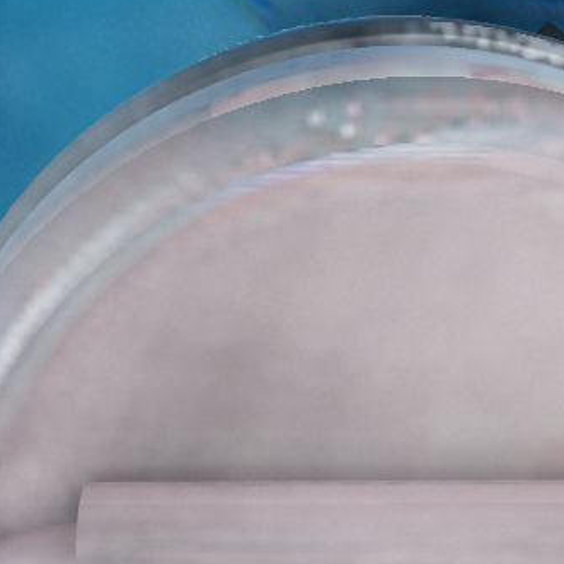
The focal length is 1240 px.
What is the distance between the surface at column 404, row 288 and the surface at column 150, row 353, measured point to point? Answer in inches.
0.8 inches
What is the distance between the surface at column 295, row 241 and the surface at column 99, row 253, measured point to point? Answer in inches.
0.6 inches
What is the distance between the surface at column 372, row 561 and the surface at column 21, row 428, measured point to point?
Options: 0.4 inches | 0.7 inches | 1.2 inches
1.2 inches
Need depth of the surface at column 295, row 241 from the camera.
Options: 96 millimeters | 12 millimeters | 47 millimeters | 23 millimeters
96 millimeters
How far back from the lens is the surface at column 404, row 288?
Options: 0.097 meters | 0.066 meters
0.097 meters
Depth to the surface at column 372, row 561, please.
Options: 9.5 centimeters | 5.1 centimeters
9.5 centimeters
